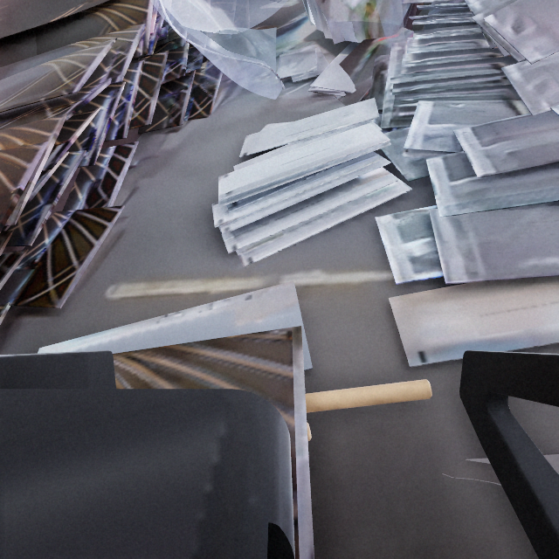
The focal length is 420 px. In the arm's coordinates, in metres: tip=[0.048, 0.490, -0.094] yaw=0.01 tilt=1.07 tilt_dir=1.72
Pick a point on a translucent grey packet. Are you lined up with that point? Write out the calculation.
Translucent grey packet: at (507, 236)
Spot straight below the gripper: (292, 383)
Gap right in the picture: about 0.087 m
Gap up in the picture: about 0.065 m
Picture right, in the arm's axes = (cos(yaw), sin(yaw)) = (cos(0.01), sin(0.01)) = (1.000, 0.010)
Picture up, in the arm's axes = (-sin(yaw), cos(yaw)) = (-0.010, 1.000)
Move = gap right * picture right + gap up * picture up = 0.087 * (1.000, 0.010) + 0.065 * (-0.010, 1.000) = (0.086, 0.066) m
Goal = tip + move = (0.048, 0.490) + (0.086, 0.066) = (0.134, 0.556) m
Length of the move = sqrt(0.086^2 + 0.066^2) = 0.108 m
Lined up (within 0.02 m)? 0.108 >= 0.02, so no
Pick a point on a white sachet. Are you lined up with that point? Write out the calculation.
White sachet: at (278, 137)
Spot straight below the gripper: (292, 383)
Gap right in the picture: about -0.009 m
Gap up in the picture: about 0.205 m
Picture right, in the arm's axes = (cos(yaw), sin(yaw)) = (cos(0.01), sin(0.01)) = (1.000, 0.010)
Picture up, in the arm's axes = (-sin(yaw), cos(yaw)) = (-0.010, 1.000)
Move = gap right * picture right + gap up * picture up = -0.009 * (1.000, 0.010) + 0.205 * (-0.010, 1.000) = (-0.011, 0.205) m
Goal = tip + move = (0.048, 0.490) + (-0.011, 0.205) = (0.037, 0.695) m
Length of the move = sqrt((-0.011)^2 + 0.205^2) = 0.205 m
Lined up (within 0.02 m)? 0.205 >= 0.02, so no
